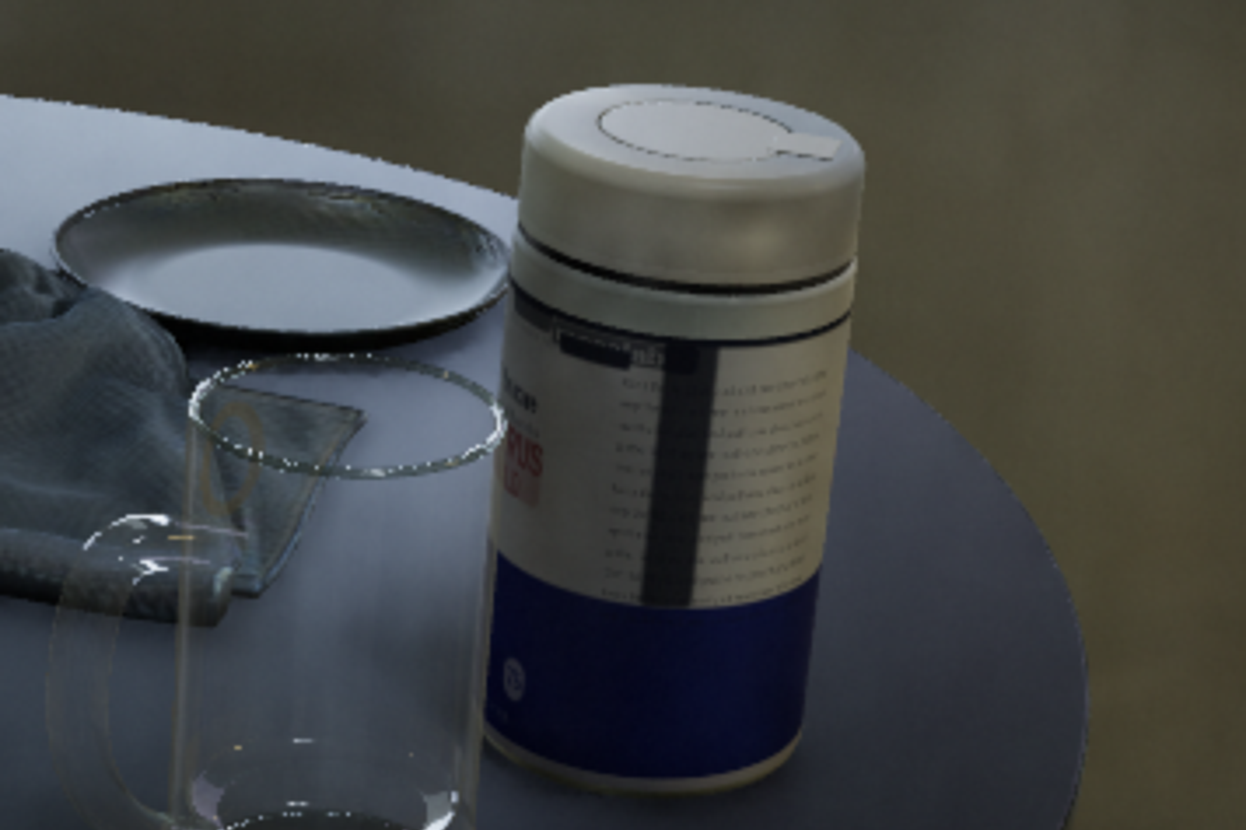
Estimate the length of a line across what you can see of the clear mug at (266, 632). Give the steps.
Physical size: about 12.2 cm
Opposite edges: (56, 619), (489, 647)
Size in the image = sqrt((489 - 56)^2 + (647 - 619)^2) = 434 px
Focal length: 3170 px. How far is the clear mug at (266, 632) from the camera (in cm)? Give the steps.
Depth = focal length * physical size / size in the image = 3170 * 12.2 / 434 = 89.1 cm
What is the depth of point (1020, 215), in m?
2.008
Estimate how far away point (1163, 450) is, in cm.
207.1
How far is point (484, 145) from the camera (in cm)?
195.6
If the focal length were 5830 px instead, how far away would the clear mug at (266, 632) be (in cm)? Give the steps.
Depth = focal length * physical size / size in the image = 5830 * 12.2 / 434 = 163.9 cm
